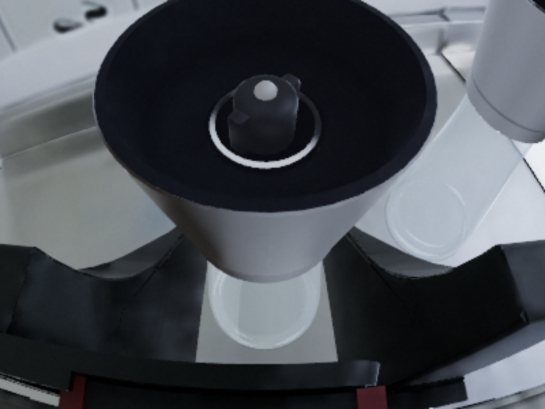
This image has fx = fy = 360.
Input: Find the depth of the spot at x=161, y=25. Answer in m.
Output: 0.07 m.
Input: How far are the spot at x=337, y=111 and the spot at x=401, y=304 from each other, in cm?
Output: 4 cm.
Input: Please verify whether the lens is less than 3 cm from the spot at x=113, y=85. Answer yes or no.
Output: No.
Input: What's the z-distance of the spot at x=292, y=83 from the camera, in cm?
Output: 7 cm.
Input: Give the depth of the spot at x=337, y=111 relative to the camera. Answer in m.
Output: 0.08 m.
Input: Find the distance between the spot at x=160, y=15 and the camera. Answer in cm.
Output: 7 cm.
